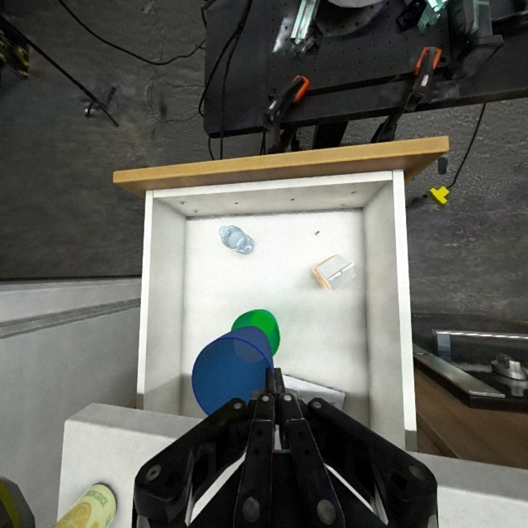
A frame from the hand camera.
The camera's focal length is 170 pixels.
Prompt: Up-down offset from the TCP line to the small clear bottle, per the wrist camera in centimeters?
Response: Up 14.9 cm

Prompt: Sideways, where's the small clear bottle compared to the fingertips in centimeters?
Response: Left 6.0 cm

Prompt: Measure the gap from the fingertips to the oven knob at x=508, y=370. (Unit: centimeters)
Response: 44.3 cm

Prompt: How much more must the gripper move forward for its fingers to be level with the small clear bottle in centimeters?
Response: 8.3 cm

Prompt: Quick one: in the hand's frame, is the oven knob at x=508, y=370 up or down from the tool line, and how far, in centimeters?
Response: Down 6.9 cm

